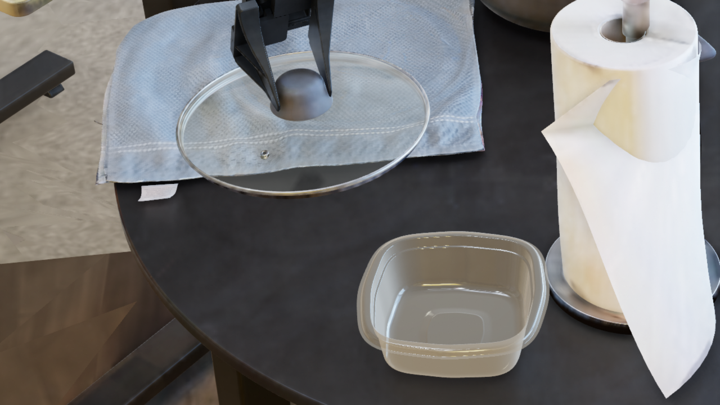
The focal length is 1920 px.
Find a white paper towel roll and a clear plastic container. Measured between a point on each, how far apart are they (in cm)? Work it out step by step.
White paper towel roll: pixel (624, 249), depth: about 170.2 cm
Clear plastic container: pixel (486, 314), depth: about 184.5 cm
Difference in the image plane: about 13.1 cm
Depth difference = 184.5 - 170.2 = 14.3 cm
Distance = sqrt(difference in the image plane^2 + depth difference^2) = sqrt(13.1^2 + 14.3^2) = 19.4 cm
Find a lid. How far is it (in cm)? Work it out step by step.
Location: (363, 127)
Edge pixels: (176, 140), (430, 108)
Apparent size = sqrt((430 - 176)^2 + (140 - 108)^2) = 256 px
Real size: about 26.7 cm
Depth = focal length * real size / apparent size = 1920 * 26.7 / 256 = 200.2 cm
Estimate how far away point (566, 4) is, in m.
2.16
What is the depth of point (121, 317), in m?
3.02
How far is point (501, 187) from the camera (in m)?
2.00
